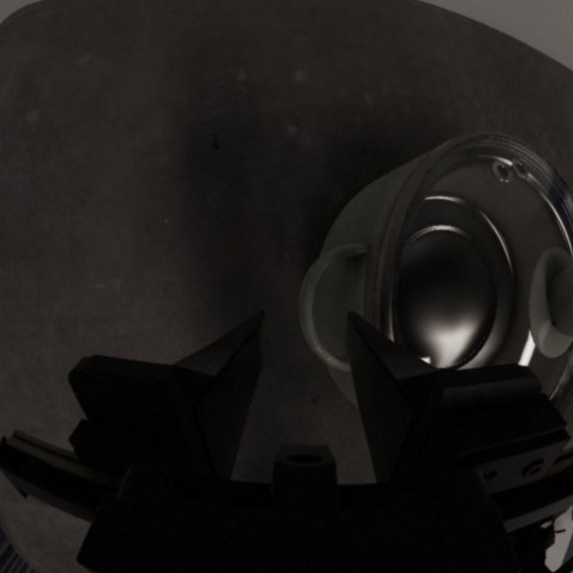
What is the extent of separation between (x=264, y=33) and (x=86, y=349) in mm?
376

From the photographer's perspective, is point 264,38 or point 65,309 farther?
point 264,38

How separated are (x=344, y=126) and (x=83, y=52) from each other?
31.3 cm

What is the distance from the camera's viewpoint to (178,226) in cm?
27.0

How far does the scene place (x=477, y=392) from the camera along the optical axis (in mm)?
55

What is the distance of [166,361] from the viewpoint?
0.267m

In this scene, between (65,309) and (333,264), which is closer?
(333,264)

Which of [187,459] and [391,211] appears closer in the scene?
[187,459]

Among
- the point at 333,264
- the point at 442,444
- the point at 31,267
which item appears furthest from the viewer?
the point at 31,267

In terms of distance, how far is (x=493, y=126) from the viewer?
1.138ft

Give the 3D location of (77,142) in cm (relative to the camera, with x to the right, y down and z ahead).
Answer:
(-20.7, -13.4, 25.0)

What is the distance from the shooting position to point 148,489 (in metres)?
0.036

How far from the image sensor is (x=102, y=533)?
0.093ft

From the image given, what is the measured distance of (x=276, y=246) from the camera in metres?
0.287

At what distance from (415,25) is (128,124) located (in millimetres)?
404

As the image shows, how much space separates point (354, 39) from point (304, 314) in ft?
1.155

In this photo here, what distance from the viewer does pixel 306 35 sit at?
296 millimetres

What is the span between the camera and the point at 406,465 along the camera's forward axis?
0.232 ft

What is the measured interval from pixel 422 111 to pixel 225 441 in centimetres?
38.7

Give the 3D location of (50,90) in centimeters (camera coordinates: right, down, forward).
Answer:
(-26.1, -20.4, 24.1)

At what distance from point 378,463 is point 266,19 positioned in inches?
16.47

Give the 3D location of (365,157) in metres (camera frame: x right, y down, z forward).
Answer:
(0.080, -0.130, 0.305)

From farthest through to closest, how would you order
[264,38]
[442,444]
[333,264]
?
[264,38]
[333,264]
[442,444]
